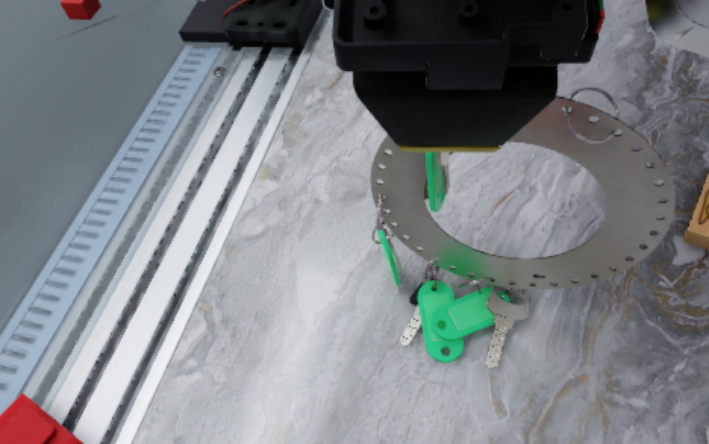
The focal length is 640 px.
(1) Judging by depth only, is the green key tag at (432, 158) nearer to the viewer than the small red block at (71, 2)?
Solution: yes
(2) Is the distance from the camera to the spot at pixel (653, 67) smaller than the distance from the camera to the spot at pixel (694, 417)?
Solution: no
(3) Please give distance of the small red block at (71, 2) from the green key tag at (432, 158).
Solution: approx. 52.0 centimetres
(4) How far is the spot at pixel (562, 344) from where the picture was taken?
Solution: approx. 36.0 centimetres
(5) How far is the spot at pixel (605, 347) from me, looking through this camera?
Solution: approx. 35.6 centimetres
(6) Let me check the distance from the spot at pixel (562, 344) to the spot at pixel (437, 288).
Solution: approx. 7.7 centimetres
